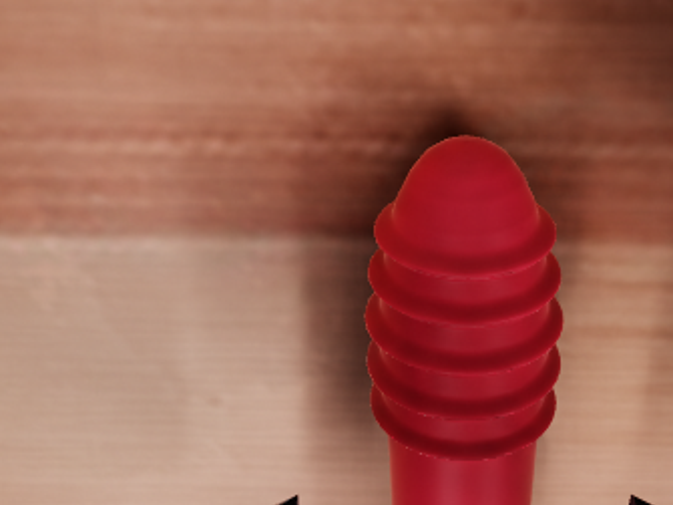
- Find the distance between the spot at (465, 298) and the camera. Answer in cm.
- Somewhere near 10.5 centimeters.
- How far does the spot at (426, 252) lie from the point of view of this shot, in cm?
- 10.4 centimeters from the camera.
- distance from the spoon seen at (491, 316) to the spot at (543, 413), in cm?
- I get 1.8 centimeters.
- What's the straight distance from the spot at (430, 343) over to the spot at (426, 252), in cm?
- Best guess: 1.0 centimeters.
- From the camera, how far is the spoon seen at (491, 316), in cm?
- Maybe 10.4 centimeters.
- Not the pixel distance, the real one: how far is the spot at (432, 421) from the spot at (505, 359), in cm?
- Close to 1.1 centimeters.
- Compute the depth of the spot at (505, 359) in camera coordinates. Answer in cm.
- Close to 10.7 centimeters.
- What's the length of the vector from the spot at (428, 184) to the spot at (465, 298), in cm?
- 1.2 centimeters
